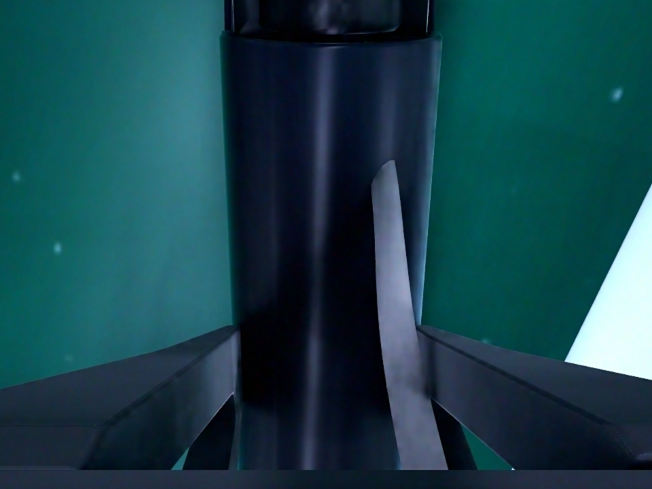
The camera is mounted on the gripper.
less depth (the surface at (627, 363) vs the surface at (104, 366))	The surface at (104, 366)
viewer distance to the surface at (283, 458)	125 mm
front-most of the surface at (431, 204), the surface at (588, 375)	The surface at (588, 375)
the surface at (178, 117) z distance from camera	161 mm
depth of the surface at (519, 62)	158 mm
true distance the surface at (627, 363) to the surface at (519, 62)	88 mm
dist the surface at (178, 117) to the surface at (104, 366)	95 mm
